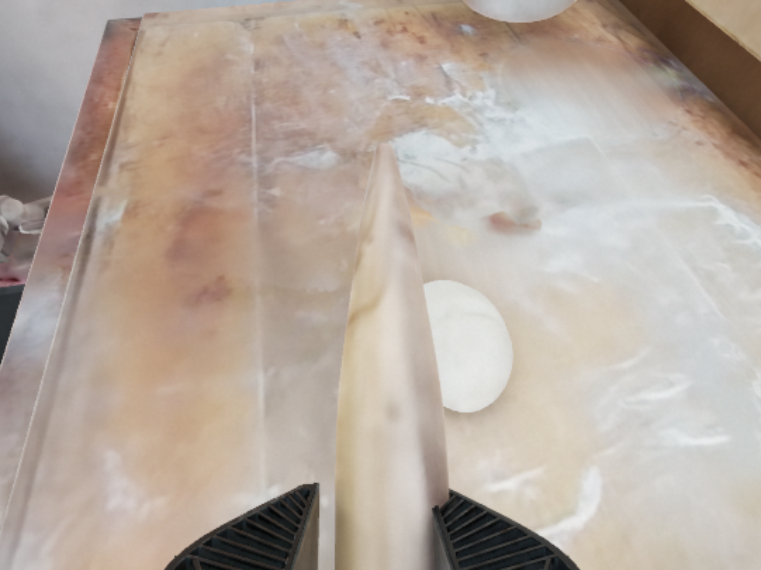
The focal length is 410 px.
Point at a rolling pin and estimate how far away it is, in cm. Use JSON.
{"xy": [403, 406], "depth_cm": 11.1}
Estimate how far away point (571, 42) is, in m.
0.401
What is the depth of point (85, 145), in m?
0.341
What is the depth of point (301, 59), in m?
0.383
